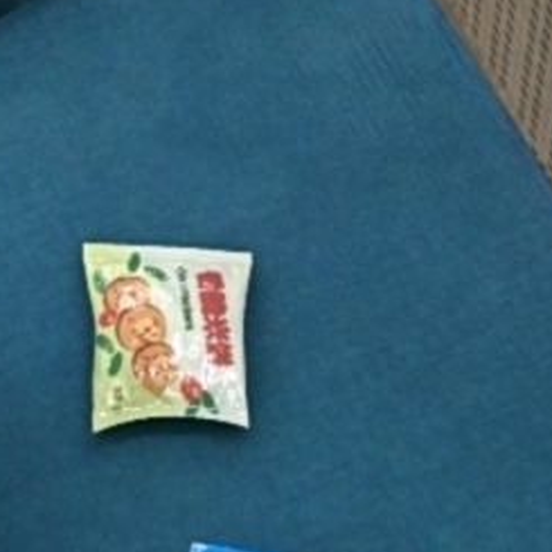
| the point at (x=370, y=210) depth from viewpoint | 1.41m |
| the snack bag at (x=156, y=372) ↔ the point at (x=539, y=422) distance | 0.20m |
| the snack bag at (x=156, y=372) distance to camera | 1.32m |
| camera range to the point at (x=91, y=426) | 1.34m |
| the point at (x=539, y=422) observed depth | 1.34m |
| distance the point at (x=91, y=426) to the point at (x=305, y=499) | 0.12m |
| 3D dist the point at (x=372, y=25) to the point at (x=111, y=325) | 0.26m |
